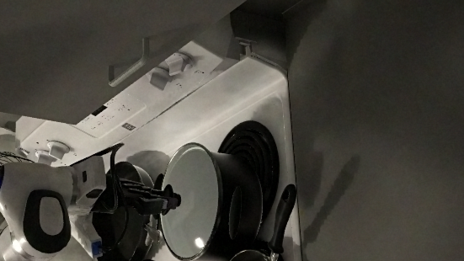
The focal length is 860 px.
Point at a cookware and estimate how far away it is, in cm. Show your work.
Position in the image: (196, 193)
Edge pixels: (188, 259), (195, 142)
Size in pixels = √((195 - 188)² + (259 - 142)²) = 117 px
Physical size ≈ 23.1 cm
Depth = focal length × physical size / size in pixels = 860 × 23.1 / 117 = 169.8 cm
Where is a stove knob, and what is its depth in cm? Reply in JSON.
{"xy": [184, 62], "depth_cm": 162.3}
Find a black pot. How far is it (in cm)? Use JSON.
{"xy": [244, 214], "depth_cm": 164.4}
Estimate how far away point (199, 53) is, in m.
1.609
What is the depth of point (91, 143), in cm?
201.9
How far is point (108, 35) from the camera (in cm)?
109.1
